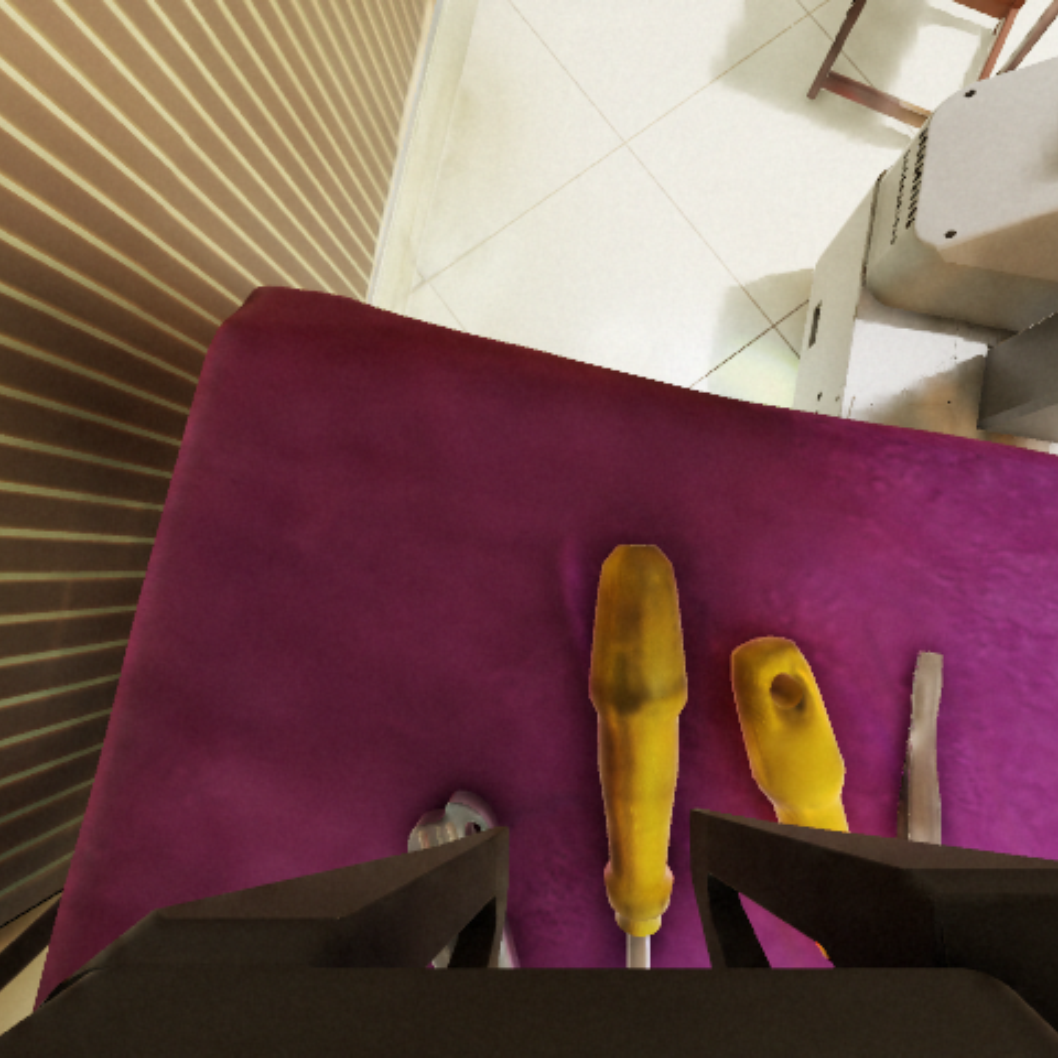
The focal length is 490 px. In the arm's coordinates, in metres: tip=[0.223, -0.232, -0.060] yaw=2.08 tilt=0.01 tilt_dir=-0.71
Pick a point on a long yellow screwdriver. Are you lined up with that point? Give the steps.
Long yellow screwdriver: at (651, 708)
Where the gripper would land: (596, 776)
Offset right in the image ≈ 0.013 m
Offset up in the image ≈ 0.027 m
Image right, in the arm's axes = (cos(yaw), sin(yaw)) = (cos(2.08), sin(2.08)) = (-0.487, 0.873)
Image up, in the arm's axes = (-sin(yaw), cos(yaw)) = (-0.873, -0.487)
Move = offset right × image right + offset up × image up = 0.013 × (-0.487, 0.873) + 0.027 × (-0.873, -0.487) = (-0.030, -0.002) m
Goal = tip + move = (0.223, -0.232) + (-0.030, -0.002) = (0.193, -0.234) m
Length of the move = √((-0.030)² + (-0.002)²) = 0.030 m
Lined up (within 0.02 m)? 0.030 ≥ 0.02, so no
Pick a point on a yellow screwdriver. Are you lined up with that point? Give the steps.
Yellow screwdriver: at (803, 768)
Where the gripper would land: (596, 776)
Offset right in the image ≈ 0.052 m
Offset up in the image ≈ 0.011 m
Image right, in the arm's axes = (cos(yaw), sin(yaw)) = (cos(2.08), sin(2.08)) = (-0.487, 0.873)
Image up, in the arm's axes = (-sin(yaw), cos(yaw)) = (-0.873, -0.487)
Move = offset right × image right + offset up × image up = 0.052 × (-0.487, 0.873) + 0.011 × (-0.873, -0.487) = (-0.035, 0.040) m
Goal = tip + move = (0.223, -0.232) + (-0.035, 0.040) = (0.188, -0.192) m
Length of the move = √((-0.035)² + 0.040²) = 0.053 m
Lined up (within 0.02 m)? 0.053 ≥ 0.02, so no
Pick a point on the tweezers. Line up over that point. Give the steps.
Tweezers: at (915, 812)
Where the gripper would land: (596, 776)
Offset right in the image ≈ 0.089 m
Offset up in the image ≈ -0.006 m
Image right, in the arm's axes = (cos(yaw), sin(yaw)) = (cos(2.08), sin(2.08)) = (-0.487, 0.873)
Image up, in the arm's axes = (-sin(yaw), cos(yaw)) = (-0.873, -0.487)
Move = offset right × image right + offset up × image up = 0.089 × (-0.487, 0.873) + (-0.006) × (-0.873, -0.487) = (-0.038, 0.081) m
Goal = tip + move = (0.223, -0.232) + (-0.038, 0.081) = (0.185, -0.151) m
Length of the move = √((-0.038)² + 0.081²) = 0.089 m
Already lined up (within 0.02 m)? 0.089 ≥ 0.02, so no
